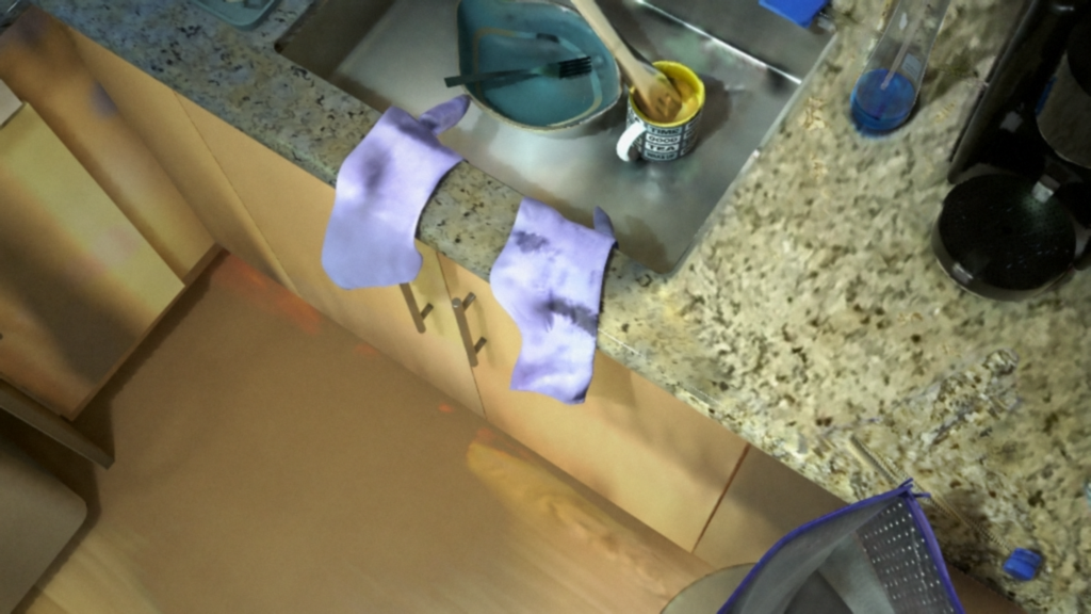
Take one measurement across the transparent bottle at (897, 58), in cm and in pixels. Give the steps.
Real span ~ 5.0 cm
Opposite edges: (875, 48), (924, 70)
Apparent span = sqrt((924 - 875)**2 + (70 - 48)**2) = 54 px
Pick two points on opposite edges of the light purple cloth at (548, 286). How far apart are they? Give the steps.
Real span ~ 17.9 cm
Opposite edges: (527, 391), (563, 216)
Apparent span = sqrt((563 - 527)**2 + (391 - 216)**2) = 179 px
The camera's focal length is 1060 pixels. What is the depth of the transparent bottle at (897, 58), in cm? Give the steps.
Distance from the camera = focal length * real span / apparent span = 1060 * 5.0 / 54 = 98.1 cm
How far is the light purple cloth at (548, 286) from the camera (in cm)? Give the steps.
Distance from the camera = focal length * real span / apparent span = 1060 * 17.9 / 179 = 106.0 cm
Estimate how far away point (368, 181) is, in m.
1.077
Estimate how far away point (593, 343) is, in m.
1.015
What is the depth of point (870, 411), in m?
0.973
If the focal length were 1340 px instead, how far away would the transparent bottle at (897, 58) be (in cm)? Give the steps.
Distance from the camera = focal length * real span / apparent span = 1340 * 5.0 / 54 = 124.1 cm
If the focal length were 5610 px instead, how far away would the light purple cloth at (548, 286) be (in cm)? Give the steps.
Distance from the camera = focal length * real span / apparent span = 5610 * 17.9 / 179 = 561.0 cm
